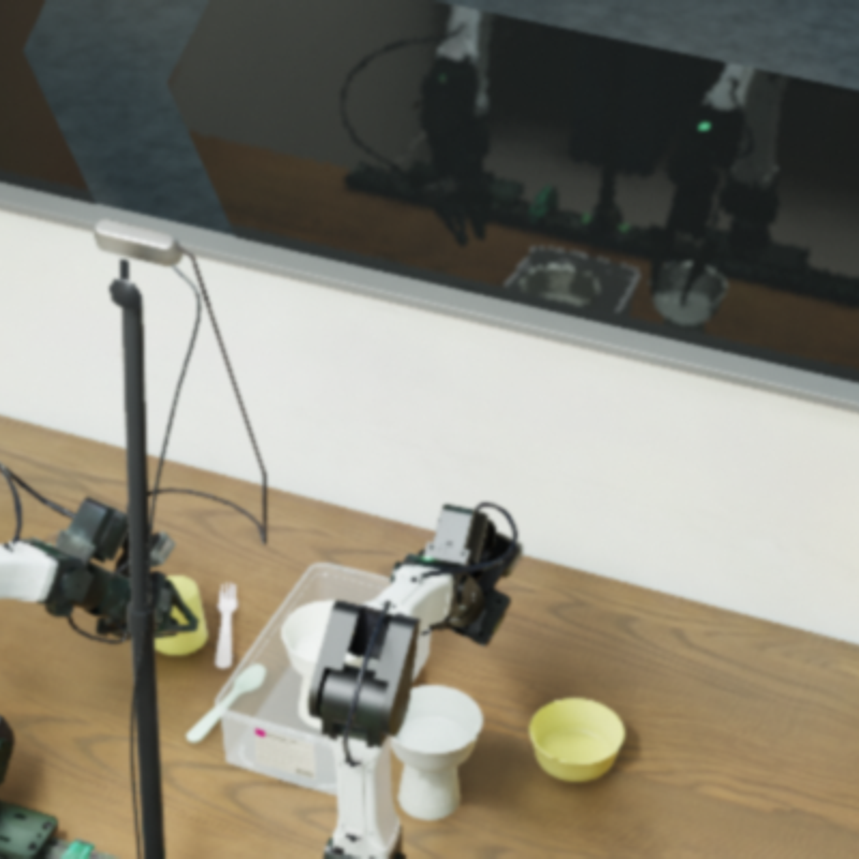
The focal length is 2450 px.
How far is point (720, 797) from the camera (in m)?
3.06
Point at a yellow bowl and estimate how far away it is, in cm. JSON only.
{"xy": [578, 741], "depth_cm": 312.4}
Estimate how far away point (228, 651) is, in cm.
322.1
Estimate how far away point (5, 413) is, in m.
3.62
